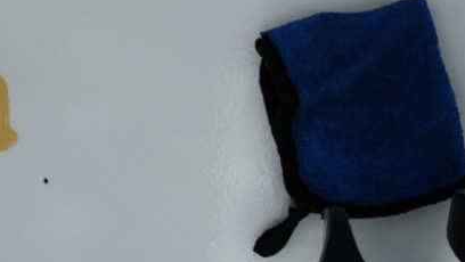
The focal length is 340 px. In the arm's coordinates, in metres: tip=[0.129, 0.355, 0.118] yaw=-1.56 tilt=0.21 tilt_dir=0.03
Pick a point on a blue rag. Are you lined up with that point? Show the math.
Blue rag: pixel (328, 100)
Going straight down, the gripper lands at: (358, 181)
Offset right in the picture ~ -0.014 m
Offset up in the picture ~ 0.044 m
Picture right, in the arm's axes = (cos(yaw), sin(yaw)) = (cos(-1.56), sin(-1.56)) = (0.011, -1.000)
Picture up, in the arm's axes = (-sin(yaw), cos(yaw)) = (1.000, 0.011)
Move = offset right * picture right + offset up * picture up = -0.014 * (0.011, -1.000) + 0.044 * (1.000, 0.011) = (0.044, 0.014) m
New position = tip + move = (0.129, 0.355) + (0.044, 0.014) = (0.173, 0.369) m
Length of the move = sqrt(0.044**2 + 0.014**2) = 0.046 m
Lined up (within 0.02 m)? 0.046 >= 0.02, so no
